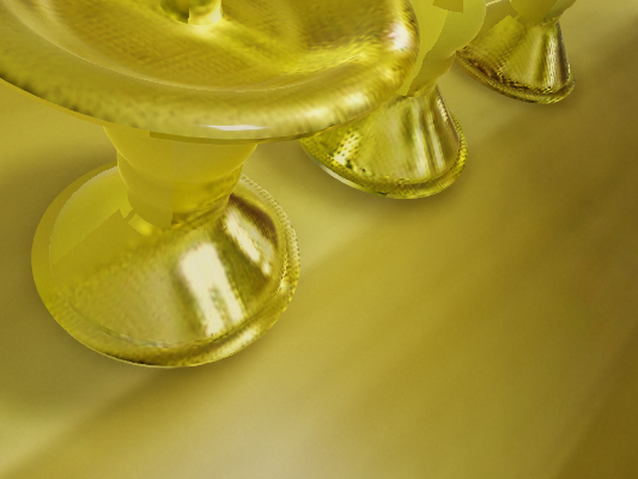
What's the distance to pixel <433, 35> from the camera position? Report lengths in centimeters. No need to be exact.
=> About 15cm.
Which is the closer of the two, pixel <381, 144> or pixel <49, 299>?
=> It's pixel <49, 299>.
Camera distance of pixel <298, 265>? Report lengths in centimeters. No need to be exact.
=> 15cm, roughly.
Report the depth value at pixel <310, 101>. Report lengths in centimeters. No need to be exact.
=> Close to 7cm.
